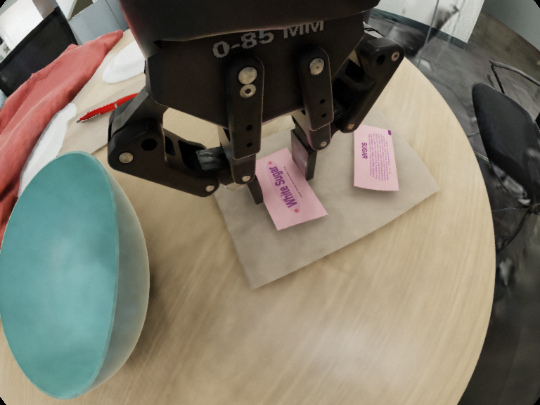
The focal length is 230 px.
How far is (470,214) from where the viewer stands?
0.142m

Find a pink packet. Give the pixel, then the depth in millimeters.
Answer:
(373, 144), 166 millimeters

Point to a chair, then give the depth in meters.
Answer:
[522, 152], 0.439 meters

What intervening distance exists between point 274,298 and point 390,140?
5.95 inches

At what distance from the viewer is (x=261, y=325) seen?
131mm

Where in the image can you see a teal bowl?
(76,204)

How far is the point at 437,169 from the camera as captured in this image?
0.527 feet

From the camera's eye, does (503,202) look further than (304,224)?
Yes

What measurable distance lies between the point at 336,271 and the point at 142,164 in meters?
0.126

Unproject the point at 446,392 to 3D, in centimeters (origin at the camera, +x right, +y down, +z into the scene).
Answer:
(13.1, 14.1, 9.0)

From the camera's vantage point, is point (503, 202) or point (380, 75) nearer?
point (380, 75)

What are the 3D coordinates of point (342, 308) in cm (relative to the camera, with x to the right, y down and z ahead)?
(4.6, 6.7, 13.0)

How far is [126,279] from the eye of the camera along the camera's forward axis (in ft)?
0.286

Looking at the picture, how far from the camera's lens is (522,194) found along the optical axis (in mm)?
410

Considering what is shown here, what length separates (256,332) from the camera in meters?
0.129

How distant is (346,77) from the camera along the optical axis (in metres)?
0.104

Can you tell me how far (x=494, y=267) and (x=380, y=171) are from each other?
0.448 ft

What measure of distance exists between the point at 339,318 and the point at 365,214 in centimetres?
7.3

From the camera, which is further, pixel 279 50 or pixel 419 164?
pixel 419 164

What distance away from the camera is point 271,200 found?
6.09 inches
